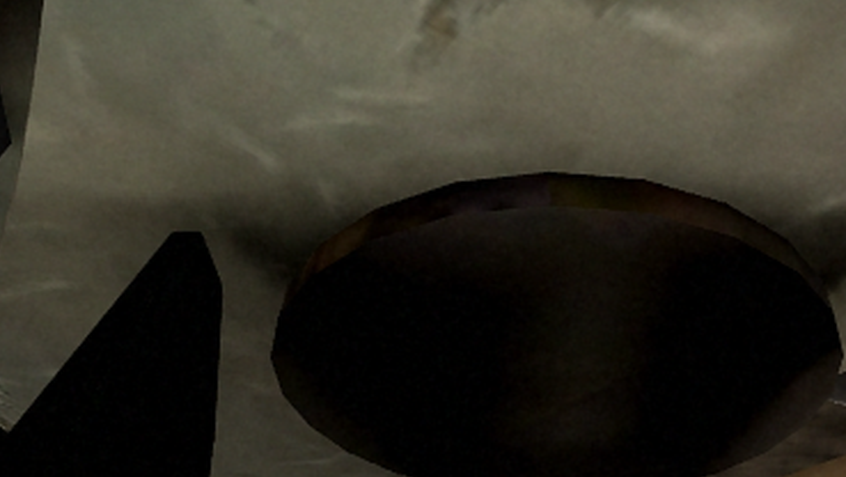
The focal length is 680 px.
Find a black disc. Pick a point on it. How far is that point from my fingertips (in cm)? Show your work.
Where the fingertips would meet: pixel (545, 302), depth ~ 9.4 cm
Black disc: pixel (654, 342), depth ~ 9.7 cm
Forward = object depth - fingertip depth = 9.7 - 9.4 = 0.3 cm
Right of the fingertips ~ 1.6 cm
Down from the fingertips ~ 0.6 cm
Straight-line distance = sqrt(forward**2 + right**2 + down**2) = sqrt(0.3**2 + 1.6**2 + 0.6**2) = 1.7 cm
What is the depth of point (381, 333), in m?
0.098
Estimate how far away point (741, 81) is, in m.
0.073
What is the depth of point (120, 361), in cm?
6.9
